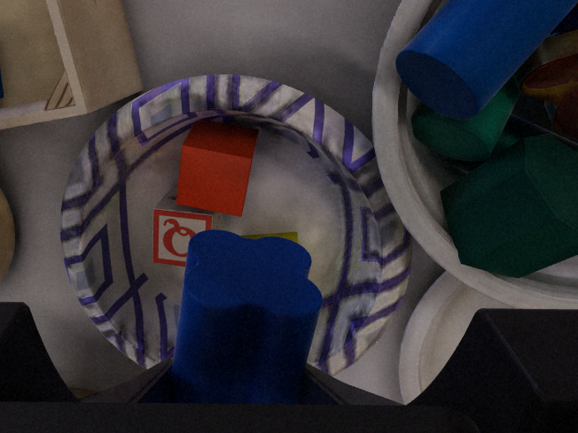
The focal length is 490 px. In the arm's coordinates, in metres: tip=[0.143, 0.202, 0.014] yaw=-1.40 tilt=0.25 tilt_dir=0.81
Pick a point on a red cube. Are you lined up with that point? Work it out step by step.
Red cube: pixel (227, 181)
Spot straight below the gripper: (254, 266)
Error right in the image ≈ -0.012 m
Error up in the image ≈ 0.040 m
Image right, in the arm's axes = (cos(yaw), sin(yaw)) = (cos(-1.40), sin(-1.40)) = (0.170, -0.985)
Image up, in the arm's axes = (-sin(yaw), cos(yaw)) = (0.985, 0.170)
Move = error right × image right + error up × image up = -0.012 × (0.170, -0.985) + 0.040 × (0.985, 0.170) = (0.037, 0.019) m
Goal = tip + move = (0.143, 0.202) + (0.037, 0.019) = (0.180, 0.221) m
Distance to move = √(0.037² + 0.019²) = 0.042 m
Lined up (within 0.02 m)? 0.042 ≥ 0.02, so no
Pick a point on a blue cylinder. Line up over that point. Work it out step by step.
Blue cylinder: pixel (514, 13)
Spot straight below the gripper: (254, 266)
Error right in the image ≈ 0.072 m
Error up in the image ≈ 0.108 m
Image right, in the arm's axes = (cos(yaw), sin(yaw)) = (cos(-1.40), sin(-1.40)) = (0.170, -0.985)
Image up, in the arm's axes = (-sin(yaw), cos(yaw)) = (0.985, 0.170)
Move = error right × image right + error up × image up = 0.072 × (0.170, -0.985) + 0.108 × (0.985, 0.170) = (0.119, -0.053) m
Goal = tip + move = (0.143, 0.202) + (0.119, -0.053) = (0.262, 0.149) m
Distance to move = √(0.119² + (-0.053)²) = 0.130 m
Lined up before the move (within 0.02 m)? 0.130 ≥ 0.02, so no
